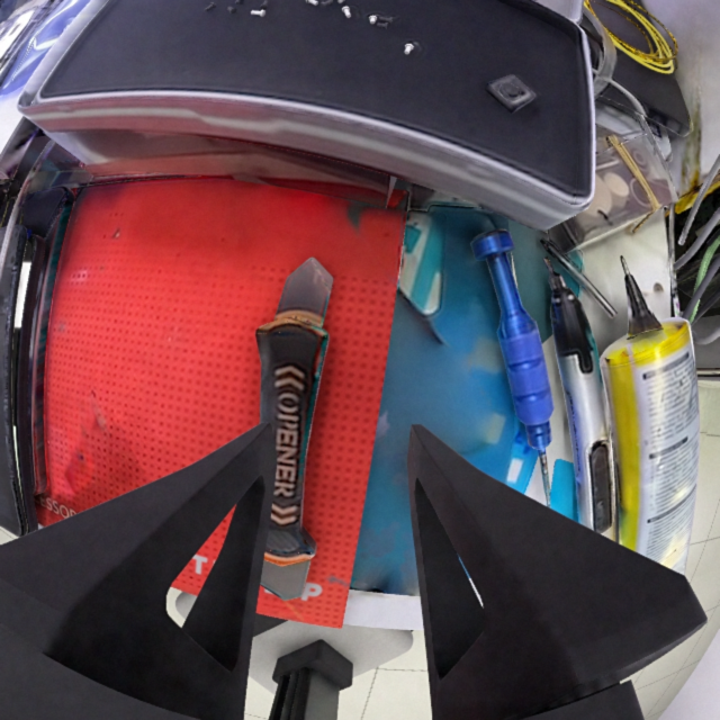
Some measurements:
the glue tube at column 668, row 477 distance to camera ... 97 millimeters
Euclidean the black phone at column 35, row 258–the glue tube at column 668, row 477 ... 295 millimeters
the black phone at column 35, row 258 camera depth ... 118 millimeters
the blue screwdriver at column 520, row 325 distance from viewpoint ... 118 millimeters
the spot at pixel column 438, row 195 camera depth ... 135 millimeters
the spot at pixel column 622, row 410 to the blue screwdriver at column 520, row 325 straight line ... 52 millimeters
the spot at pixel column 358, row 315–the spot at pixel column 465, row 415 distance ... 56 millimeters
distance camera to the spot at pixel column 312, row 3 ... 75 millimeters
